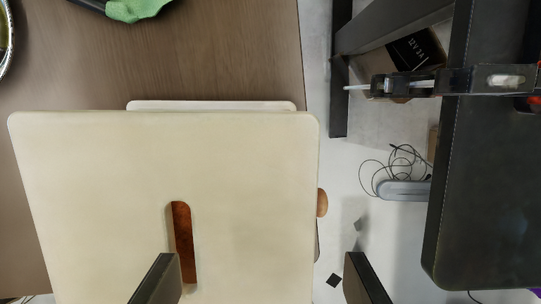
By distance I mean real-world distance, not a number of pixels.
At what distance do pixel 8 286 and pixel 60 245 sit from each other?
24.8 cm

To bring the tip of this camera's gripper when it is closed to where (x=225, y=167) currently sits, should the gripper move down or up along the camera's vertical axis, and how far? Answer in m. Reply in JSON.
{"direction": "up", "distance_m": 0.044}

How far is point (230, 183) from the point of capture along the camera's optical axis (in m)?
0.13

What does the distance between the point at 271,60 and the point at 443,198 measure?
7.19 inches

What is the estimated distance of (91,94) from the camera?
22.6 cm

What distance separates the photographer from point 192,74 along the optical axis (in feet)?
0.72

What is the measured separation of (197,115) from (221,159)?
0.02 meters

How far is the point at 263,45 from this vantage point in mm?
215

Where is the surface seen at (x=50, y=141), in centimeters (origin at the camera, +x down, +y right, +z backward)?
(-0.5, -10.6, -12.0)

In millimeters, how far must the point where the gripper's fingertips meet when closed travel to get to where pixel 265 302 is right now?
45

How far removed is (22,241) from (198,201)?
0.27 metres

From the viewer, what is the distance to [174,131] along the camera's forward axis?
120 mm

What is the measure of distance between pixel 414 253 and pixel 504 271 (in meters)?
0.99

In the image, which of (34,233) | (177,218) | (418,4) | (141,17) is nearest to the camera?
(177,218)

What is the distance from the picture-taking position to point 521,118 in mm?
186

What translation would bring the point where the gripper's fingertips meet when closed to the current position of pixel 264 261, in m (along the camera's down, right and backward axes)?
(0.010, 0.000, -0.019)

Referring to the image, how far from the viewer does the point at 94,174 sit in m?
0.12

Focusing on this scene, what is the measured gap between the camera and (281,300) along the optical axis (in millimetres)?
147

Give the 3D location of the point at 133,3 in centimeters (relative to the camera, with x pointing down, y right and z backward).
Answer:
(-12.2, -11.3, -20.5)

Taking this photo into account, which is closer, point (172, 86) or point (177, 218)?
point (177, 218)

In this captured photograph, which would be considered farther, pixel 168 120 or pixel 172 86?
pixel 172 86

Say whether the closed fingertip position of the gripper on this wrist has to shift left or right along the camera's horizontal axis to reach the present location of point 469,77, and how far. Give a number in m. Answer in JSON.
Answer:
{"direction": "right", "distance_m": 0.113}

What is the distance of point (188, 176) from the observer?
126mm

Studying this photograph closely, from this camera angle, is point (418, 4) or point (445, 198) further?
point (418, 4)

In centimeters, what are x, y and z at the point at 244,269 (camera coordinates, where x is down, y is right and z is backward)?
(6.7, -1.5, -14.1)

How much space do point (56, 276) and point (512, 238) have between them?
0.33 metres

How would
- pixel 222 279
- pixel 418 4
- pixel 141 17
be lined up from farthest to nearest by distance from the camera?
pixel 418 4
pixel 141 17
pixel 222 279
